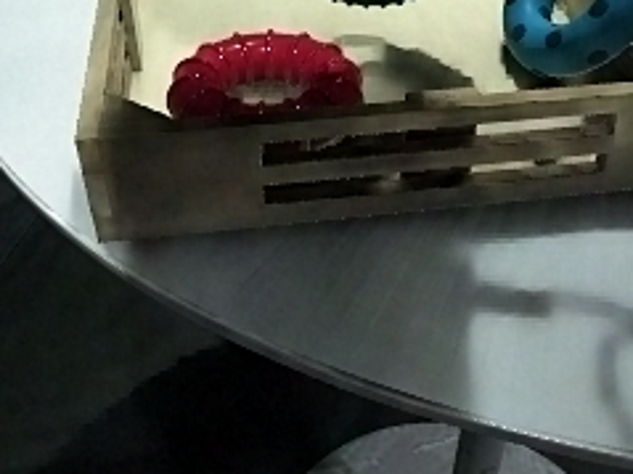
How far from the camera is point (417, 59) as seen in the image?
0.441 metres

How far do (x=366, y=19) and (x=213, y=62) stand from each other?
127 mm

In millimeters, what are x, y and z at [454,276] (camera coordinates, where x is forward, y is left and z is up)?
(320, -54, -15)

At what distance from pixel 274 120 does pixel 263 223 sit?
0.166 feet

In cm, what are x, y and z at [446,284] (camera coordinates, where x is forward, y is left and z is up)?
(31.6, -5.0, -1.8)

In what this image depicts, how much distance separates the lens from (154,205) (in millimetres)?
323

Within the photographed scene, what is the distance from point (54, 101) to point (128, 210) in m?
0.126

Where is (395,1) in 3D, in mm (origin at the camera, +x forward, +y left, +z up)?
(398, -40, 119)

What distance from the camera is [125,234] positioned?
13.04 inches

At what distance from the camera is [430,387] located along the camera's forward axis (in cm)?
28.0

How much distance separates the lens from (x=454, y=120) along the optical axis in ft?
1.036

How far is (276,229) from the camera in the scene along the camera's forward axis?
1.120 feet

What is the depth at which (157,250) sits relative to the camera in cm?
33.3

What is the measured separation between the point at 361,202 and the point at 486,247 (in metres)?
0.054

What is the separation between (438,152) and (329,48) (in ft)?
0.338

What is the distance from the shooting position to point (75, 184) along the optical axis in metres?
0.365

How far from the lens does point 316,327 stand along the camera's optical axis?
30.1 centimetres
